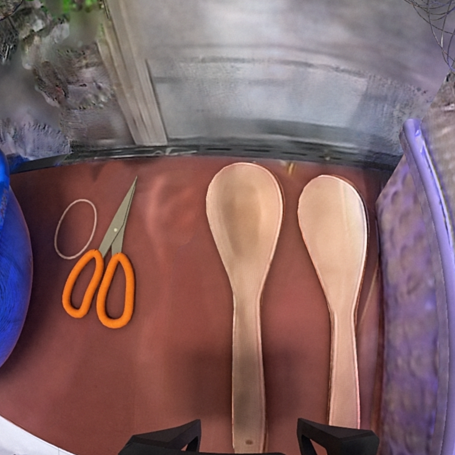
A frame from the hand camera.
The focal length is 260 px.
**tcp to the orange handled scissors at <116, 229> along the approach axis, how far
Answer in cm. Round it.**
Around 10 centimetres

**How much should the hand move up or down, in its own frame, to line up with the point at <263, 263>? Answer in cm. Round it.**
Up by 12 centimetres

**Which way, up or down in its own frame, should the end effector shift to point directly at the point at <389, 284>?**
Up

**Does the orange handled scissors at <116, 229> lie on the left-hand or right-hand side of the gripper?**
Left

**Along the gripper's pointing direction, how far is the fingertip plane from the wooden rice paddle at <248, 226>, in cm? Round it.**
Around 10 centimetres

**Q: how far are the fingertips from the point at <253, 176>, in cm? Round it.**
Around 26 centimetres

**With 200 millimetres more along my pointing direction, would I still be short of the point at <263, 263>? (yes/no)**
No

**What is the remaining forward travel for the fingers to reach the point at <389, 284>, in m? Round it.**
Around 0.06 metres

